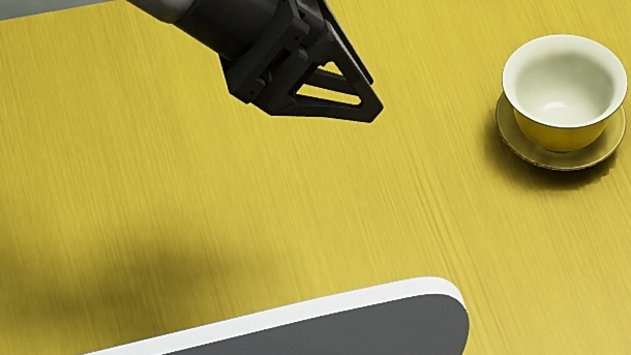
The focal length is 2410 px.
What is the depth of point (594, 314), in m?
1.69
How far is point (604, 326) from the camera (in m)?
1.69
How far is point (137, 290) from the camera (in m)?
1.69
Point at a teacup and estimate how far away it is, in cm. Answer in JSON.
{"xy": [570, 113], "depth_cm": 177.5}
